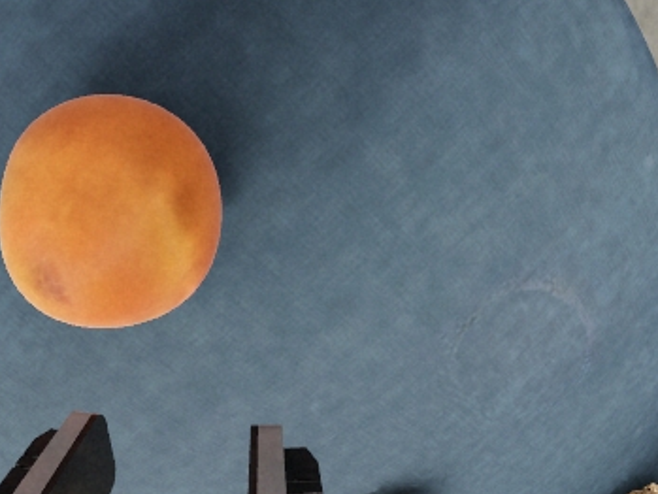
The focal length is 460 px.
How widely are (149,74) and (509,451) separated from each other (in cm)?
31.5

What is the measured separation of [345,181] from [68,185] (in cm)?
11.7

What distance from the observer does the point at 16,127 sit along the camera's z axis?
0.502ft

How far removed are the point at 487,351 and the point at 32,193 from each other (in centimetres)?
23.0

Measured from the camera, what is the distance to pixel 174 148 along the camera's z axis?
0.391 feet

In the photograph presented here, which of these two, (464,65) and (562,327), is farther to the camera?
(562,327)

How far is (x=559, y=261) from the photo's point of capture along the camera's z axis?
236 mm

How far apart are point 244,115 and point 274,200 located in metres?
0.037

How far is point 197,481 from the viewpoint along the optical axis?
9.34 inches

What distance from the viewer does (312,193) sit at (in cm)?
19.1

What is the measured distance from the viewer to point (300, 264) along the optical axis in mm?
201

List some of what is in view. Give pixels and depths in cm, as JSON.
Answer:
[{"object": "orange fruit", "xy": [91, 183], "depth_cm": 10.3}]

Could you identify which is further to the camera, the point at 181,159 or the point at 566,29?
the point at 566,29

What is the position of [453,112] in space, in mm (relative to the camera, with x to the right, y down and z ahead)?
(56, -58, 192)

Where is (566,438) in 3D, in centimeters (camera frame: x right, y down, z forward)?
(18.2, 14.8, 30.1)

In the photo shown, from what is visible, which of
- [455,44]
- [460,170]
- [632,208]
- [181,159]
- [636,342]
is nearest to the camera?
[181,159]

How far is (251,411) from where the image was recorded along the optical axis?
225 millimetres

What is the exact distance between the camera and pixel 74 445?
0.077 m
